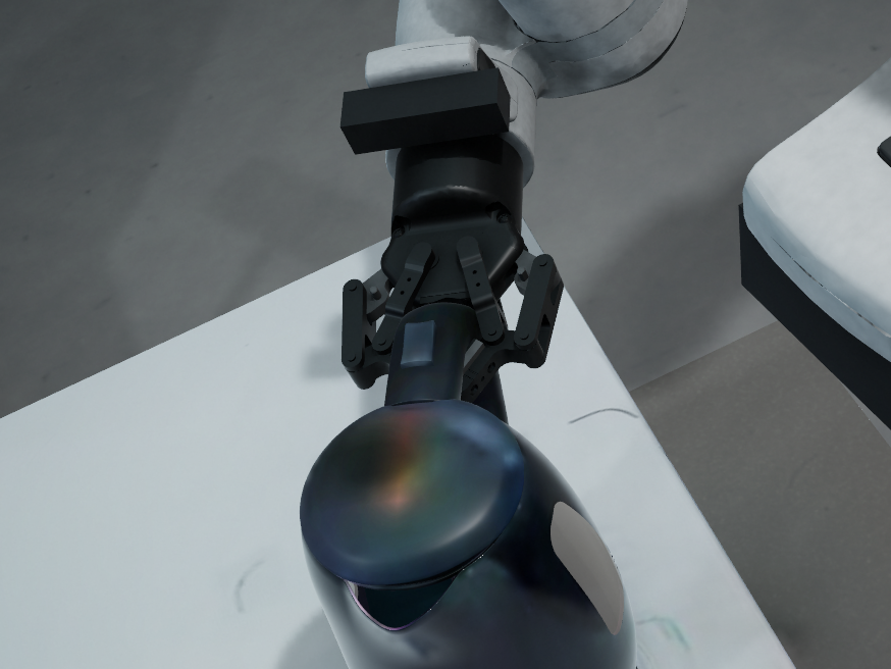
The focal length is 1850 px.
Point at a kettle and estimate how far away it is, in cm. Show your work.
Pixel: (448, 577)
Edges: (331, 627), (573, 489)
Apparent size = √((573 − 331)² + (627 − 489)²) = 279 px
Physical size ≈ 14.3 cm
Distance from the camera = focal length × physical size / apparent size = 1850 × 14.3 / 279 = 94.8 cm
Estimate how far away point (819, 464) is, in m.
2.106
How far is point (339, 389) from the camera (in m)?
1.294
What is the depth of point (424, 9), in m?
1.100
